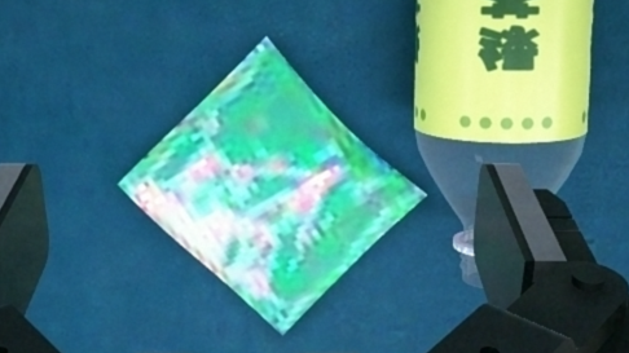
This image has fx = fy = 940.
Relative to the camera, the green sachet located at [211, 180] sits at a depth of 41 centimetres.
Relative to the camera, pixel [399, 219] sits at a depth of 41 centimetres.
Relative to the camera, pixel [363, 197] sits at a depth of 41 centimetres.
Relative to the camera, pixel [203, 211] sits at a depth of 41 centimetres.
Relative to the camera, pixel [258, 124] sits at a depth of 40 centimetres.
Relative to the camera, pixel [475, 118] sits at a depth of 35 centimetres.
